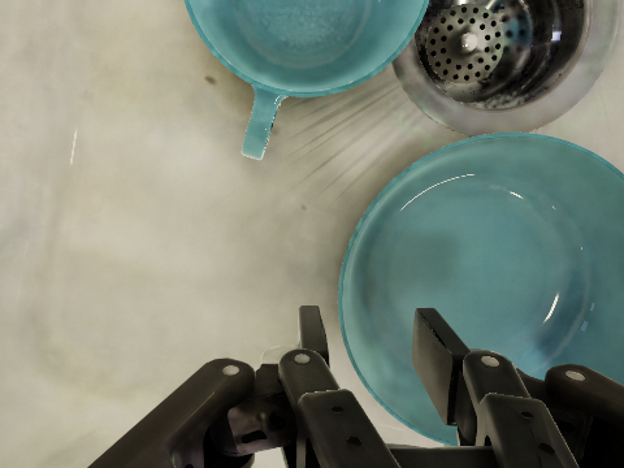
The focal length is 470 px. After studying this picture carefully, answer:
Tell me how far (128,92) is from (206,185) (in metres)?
0.061

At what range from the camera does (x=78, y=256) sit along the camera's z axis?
24.7cm

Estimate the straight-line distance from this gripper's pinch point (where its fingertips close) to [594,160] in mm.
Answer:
126

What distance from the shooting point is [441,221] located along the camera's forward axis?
0.252m

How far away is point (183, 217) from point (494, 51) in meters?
0.210

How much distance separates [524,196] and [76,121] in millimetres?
234

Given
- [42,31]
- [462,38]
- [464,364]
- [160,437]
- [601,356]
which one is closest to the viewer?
[160,437]

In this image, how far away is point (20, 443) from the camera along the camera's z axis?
8.40 inches

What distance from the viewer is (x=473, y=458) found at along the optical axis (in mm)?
93

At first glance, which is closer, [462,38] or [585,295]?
[585,295]

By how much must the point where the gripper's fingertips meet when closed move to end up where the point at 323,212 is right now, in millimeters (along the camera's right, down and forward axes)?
(-13, -47, 81)

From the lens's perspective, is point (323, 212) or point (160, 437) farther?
point (323, 212)

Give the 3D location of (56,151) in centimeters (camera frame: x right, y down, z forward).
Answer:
(-13.1, -4.2, 23.3)

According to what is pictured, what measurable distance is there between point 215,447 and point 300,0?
0.202 meters

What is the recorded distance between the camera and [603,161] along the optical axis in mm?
207

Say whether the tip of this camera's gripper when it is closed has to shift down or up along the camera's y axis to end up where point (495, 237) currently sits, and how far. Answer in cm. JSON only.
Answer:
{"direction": "up", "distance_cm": 3.3}

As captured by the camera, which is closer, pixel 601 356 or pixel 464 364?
pixel 464 364

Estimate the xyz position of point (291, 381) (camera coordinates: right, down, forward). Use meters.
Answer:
(-0.005, 0.035, 0.112)

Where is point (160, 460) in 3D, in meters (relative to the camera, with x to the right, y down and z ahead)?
(-0.027, 0.041, 0.083)

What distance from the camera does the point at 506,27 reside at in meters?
0.289

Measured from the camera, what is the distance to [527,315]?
261 mm

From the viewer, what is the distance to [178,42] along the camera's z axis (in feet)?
0.765

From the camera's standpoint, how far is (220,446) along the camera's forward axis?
0.380 ft

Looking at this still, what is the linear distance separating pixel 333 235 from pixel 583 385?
0.152 metres

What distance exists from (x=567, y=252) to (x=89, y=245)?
0.253 m

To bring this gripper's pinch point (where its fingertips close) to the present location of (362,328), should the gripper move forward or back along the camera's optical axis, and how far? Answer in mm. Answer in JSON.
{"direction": "forward", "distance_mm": 73}

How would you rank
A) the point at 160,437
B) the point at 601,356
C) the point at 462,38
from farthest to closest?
the point at 462,38
the point at 601,356
the point at 160,437
